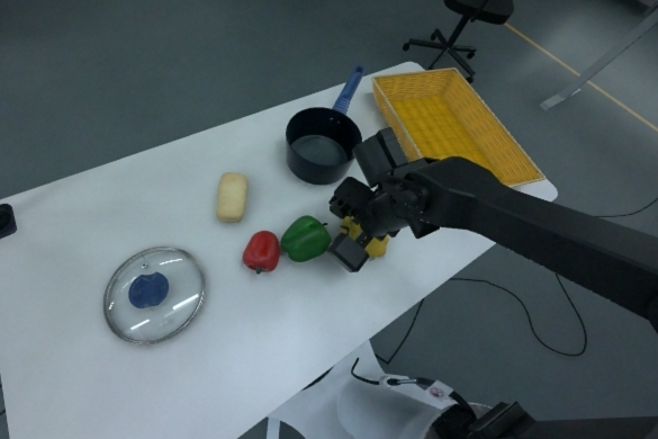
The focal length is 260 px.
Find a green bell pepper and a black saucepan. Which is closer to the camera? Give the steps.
Green bell pepper: pixel (311, 241), depth ≈ 48.4 cm
Black saucepan: pixel (317, 139), depth ≈ 66.7 cm
Depths: 48.4 < 66.7
Closer to the camera: green bell pepper
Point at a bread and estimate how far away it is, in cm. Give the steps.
Location: (233, 194)
Edge pixels: (228, 222), (234, 172)
Size in pixels = √((234 − 228)² + (222 − 172)²) = 50 px
Real size ≈ 11.0 cm
Depth = focal length × real size / size in pixels = 260 × 11.0 / 50 = 57.2 cm
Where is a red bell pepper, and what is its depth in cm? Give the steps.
Location: (264, 251)
Edge pixels: (254, 269), (273, 233)
Size in pixels = √((273 − 254)² + (269 − 233)²) = 41 px
Real size ≈ 7.7 cm
Depth = focal length × real size / size in pixels = 260 × 7.7 / 41 = 48.8 cm
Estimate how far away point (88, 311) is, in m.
0.44
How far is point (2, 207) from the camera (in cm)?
50.0
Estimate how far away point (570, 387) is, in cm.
117.8
